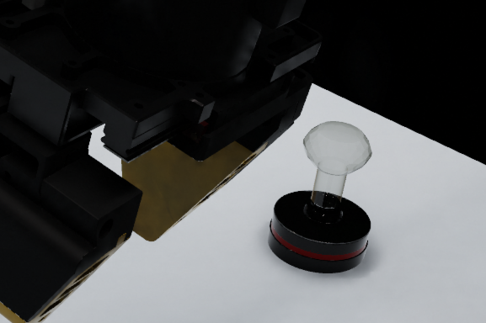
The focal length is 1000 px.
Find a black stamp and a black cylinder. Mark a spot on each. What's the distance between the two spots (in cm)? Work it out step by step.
Black stamp: pixel (300, 217), depth ≈ 52.8 cm
Black cylinder: pixel (344, 264), depth ≈ 52.1 cm
Gap in the image plane ≈ 3.3 cm
Depth gap = 52.8 - 52.1 = 0.7 cm
Straight-line distance = sqrt(gap in the image plane^2 + depth gap^2) = sqrt(3.3^2 + 0.7^2) = 3.4 cm
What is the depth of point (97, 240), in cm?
26.3
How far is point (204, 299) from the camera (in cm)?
49.4
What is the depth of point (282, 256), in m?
0.53
